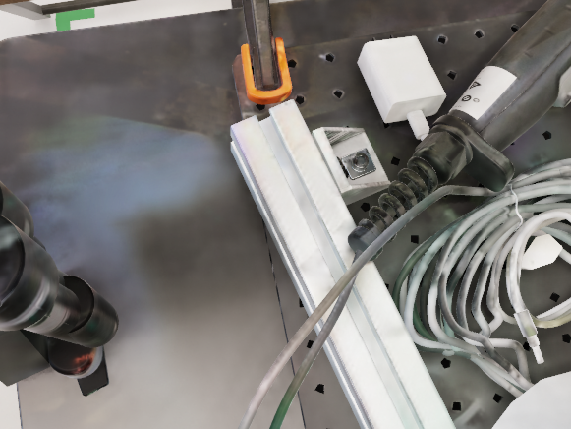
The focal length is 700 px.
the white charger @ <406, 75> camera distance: 424 millimetres
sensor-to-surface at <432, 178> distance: 384 millimetres
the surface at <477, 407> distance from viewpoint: 407 millimetres
